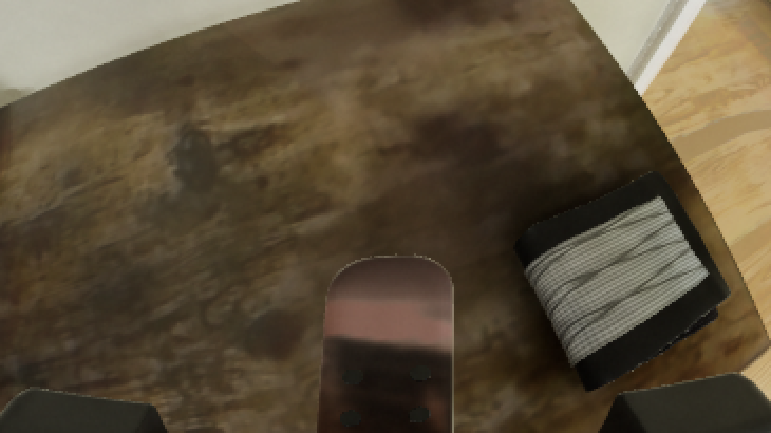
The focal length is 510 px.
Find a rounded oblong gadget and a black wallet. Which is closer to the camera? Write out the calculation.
Rounded oblong gadget: pixel (370, 358), depth ≈ 15.3 cm
Black wallet: pixel (660, 294), depth ≈ 22.6 cm
Compare the depths: 15.3 < 22.6
Answer: rounded oblong gadget
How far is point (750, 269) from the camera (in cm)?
104.4
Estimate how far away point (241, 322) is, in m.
0.25
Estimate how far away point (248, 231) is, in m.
0.27
